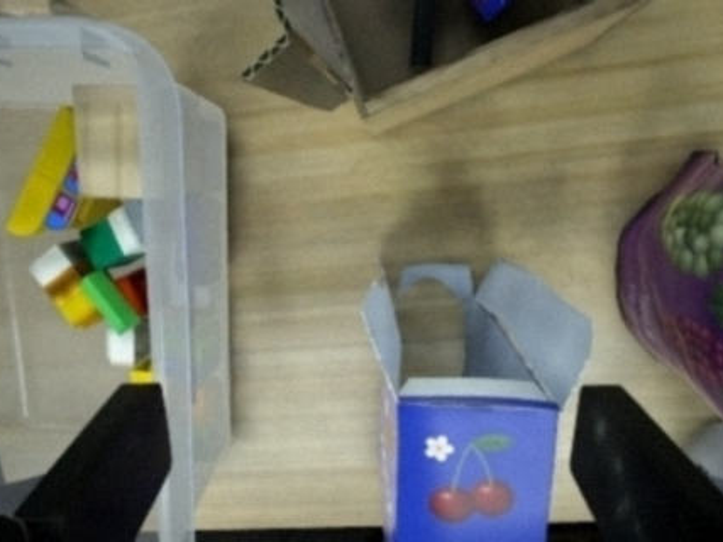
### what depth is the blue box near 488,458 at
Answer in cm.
21.8 centimetres, roughly.

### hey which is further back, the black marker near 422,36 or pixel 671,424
My answer is pixel 671,424.

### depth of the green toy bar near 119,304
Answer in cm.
It's roughly 36.1 centimetres from the lens.

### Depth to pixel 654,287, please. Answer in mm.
The depth is 316 millimetres.

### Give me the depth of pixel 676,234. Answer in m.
0.293 metres or so.

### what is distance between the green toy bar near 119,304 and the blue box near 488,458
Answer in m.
Close to 0.279 metres.

